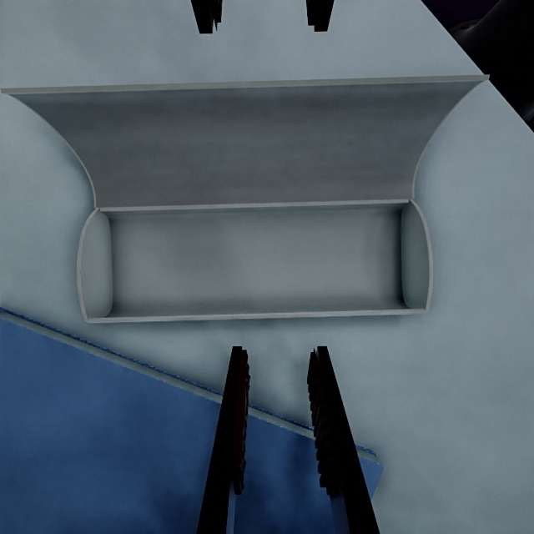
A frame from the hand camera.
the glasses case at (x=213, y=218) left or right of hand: left
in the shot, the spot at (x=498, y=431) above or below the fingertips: below
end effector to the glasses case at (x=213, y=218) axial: 5 centimetres
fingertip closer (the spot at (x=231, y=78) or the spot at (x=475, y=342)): the spot at (x=475, y=342)
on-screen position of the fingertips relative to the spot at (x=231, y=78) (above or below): below
